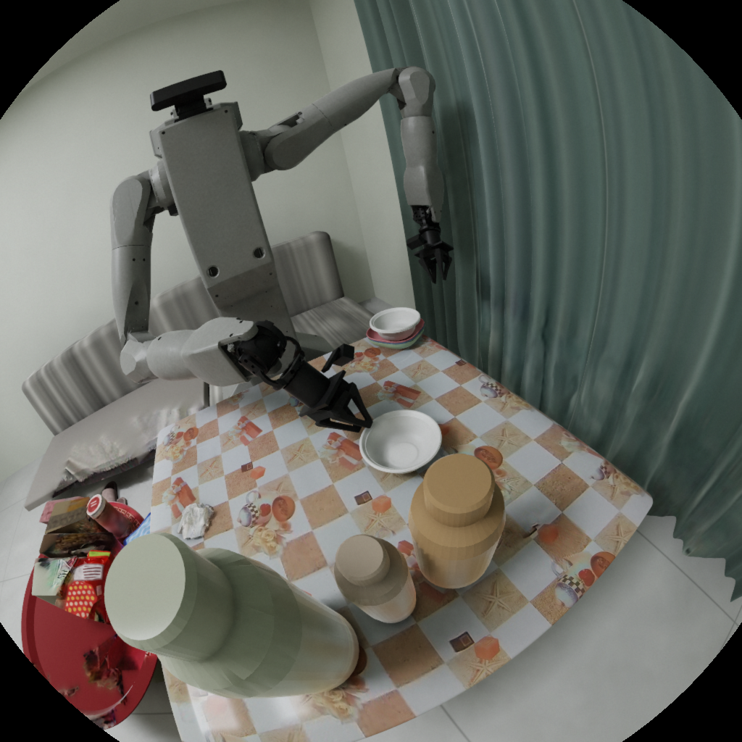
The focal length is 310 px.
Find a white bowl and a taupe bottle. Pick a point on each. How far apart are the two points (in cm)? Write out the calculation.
White bowl: pixel (406, 445), depth ≈ 53.6 cm
Taupe bottle: pixel (388, 601), depth ≈ 21.3 cm
Difference across the image ≈ 8.0 cm
Depth difference = 53.6 - 21.3 = 32.3 cm
Distance = √(difference across the image² + depth difference²) = √(8.0² + 32.3²) = 33.3 cm
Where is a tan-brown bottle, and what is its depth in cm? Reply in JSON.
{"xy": [474, 553], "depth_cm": 21.7}
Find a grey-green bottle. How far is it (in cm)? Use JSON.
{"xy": [292, 654], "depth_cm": 14.3}
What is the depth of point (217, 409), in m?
0.739
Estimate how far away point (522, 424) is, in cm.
51.8
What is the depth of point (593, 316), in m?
0.728
